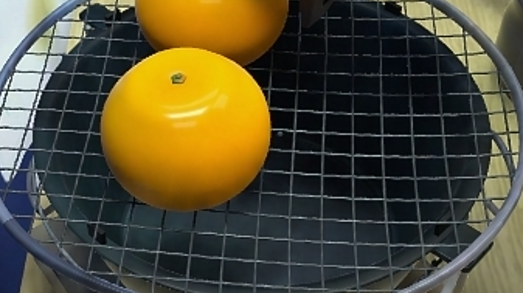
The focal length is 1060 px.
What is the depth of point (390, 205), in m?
0.603
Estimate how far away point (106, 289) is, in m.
0.439
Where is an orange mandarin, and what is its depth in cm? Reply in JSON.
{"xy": [182, 104], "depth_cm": 44.3}
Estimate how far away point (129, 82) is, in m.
0.459
